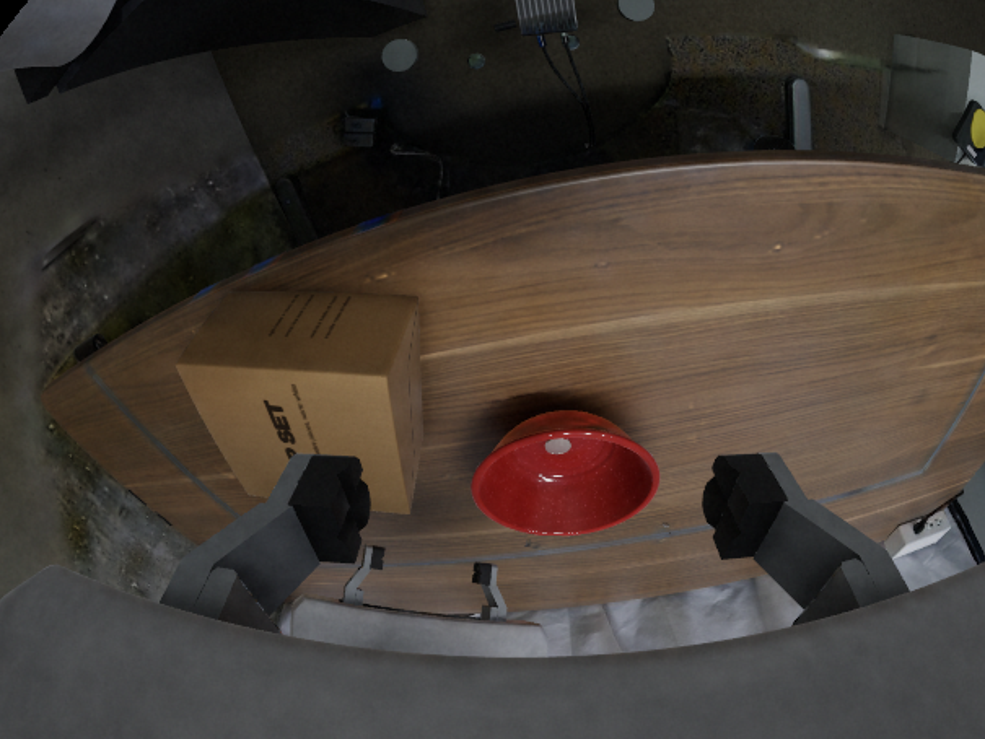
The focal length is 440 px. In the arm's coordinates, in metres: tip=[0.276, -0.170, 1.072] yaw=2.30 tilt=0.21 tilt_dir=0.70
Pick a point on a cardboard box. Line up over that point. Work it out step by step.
Cardboard box: at (347, 344)
Going straight down, the gripper lands at: (522, 82)
Error right in the image ≈ -0.108 m
Error up in the image ≈ -0.075 m
Image right, in the arm's axes = (cos(yaw), sin(yaw)) = (cos(2.30), sin(2.30)) = (-0.666, 0.746)
Image up, in the arm's axes = (-sin(yaw), cos(yaw)) = (-0.746, -0.666)
Move = error right × image right + error up × image up = -0.108 × (-0.666, 0.746) + (-0.075) × (-0.746, -0.666) = (0.128, -0.031) m
Target = tip + move = (0.276, -0.170) + (0.128, -0.031) = (0.404, -0.201) m
Distance to move = √(0.128² + (-0.031)²) = 0.132 m
Lined up to begin with (within 0.02 m)? 0.132 ≥ 0.02, so no
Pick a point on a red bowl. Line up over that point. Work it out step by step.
Red bowl: at (593, 464)
Going straight down, the gripper lands at: (522, 82)
Error right in the image ≈ 0.069 m
Error up in the image ≈ -0.271 m
Image right, in the arm's axes = (cos(yaw), sin(yaw)) = (cos(2.30), sin(2.30)) = (-0.666, 0.746)
Image up, in the arm's axes = (-sin(yaw), cos(yaw)) = (-0.746, -0.666)
Move = error right × image right + error up × image up = 0.069 × (-0.666, 0.746) + (-0.271) × (-0.746, -0.666) = (0.156, 0.232) m
Target = tip + move = (0.276, -0.170) + (0.156, 0.232) = (0.432, 0.062) m
Distance to move = √(0.156² + 0.232²) = 0.280 m
Lined up to begin with (within 0.02 m)? 0.280 ≥ 0.02, so no
